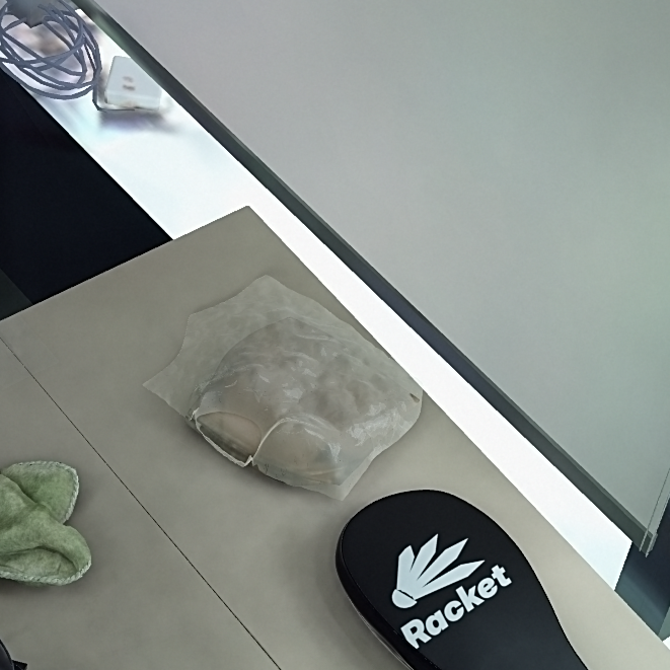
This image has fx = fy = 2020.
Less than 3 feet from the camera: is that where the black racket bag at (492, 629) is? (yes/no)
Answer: No
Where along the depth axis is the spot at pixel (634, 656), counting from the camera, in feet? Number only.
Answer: 8
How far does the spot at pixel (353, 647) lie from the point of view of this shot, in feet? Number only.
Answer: 7
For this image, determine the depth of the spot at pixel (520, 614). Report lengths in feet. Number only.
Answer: 7
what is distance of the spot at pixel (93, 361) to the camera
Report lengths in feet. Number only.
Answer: 8
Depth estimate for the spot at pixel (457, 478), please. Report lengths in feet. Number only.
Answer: 8
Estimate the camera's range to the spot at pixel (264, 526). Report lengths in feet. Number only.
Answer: 8
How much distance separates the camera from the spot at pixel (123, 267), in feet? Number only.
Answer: 8
